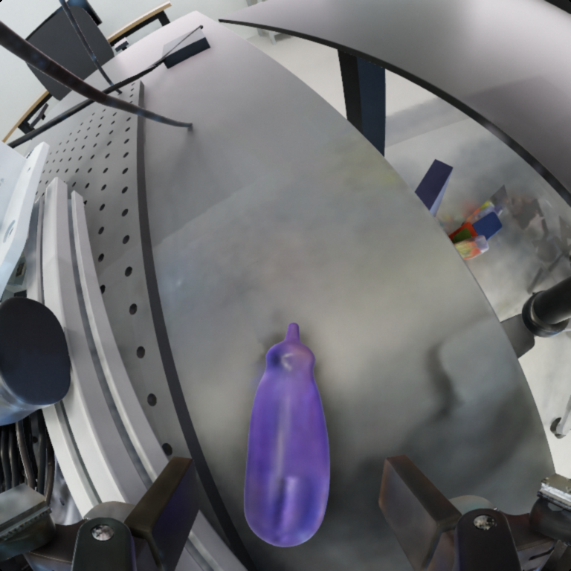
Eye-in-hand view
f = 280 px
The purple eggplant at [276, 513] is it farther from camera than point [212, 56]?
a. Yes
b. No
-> b
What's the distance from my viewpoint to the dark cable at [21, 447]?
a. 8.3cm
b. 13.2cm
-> a
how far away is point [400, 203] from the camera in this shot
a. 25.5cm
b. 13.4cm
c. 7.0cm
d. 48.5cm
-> b
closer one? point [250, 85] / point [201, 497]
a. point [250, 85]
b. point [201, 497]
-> b
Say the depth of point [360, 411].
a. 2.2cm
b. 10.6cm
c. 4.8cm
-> b
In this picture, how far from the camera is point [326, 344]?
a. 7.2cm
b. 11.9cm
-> b
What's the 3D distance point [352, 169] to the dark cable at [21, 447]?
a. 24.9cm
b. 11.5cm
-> a
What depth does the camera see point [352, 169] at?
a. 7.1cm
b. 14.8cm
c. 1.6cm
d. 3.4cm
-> b
